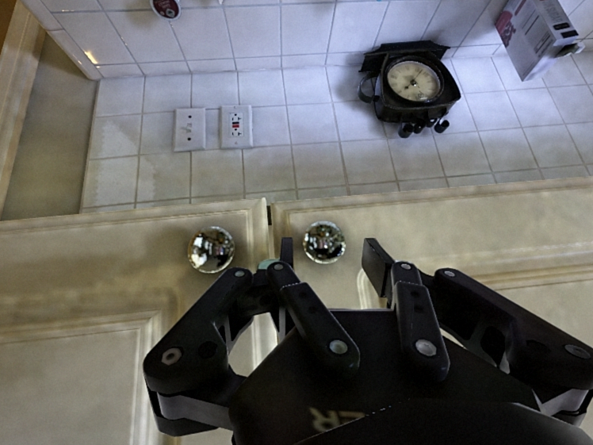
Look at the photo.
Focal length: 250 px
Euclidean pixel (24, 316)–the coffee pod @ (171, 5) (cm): 51.7
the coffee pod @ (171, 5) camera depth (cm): 43.9
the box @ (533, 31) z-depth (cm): 49.7
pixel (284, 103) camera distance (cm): 60.8
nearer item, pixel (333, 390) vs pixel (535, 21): pixel (333, 390)
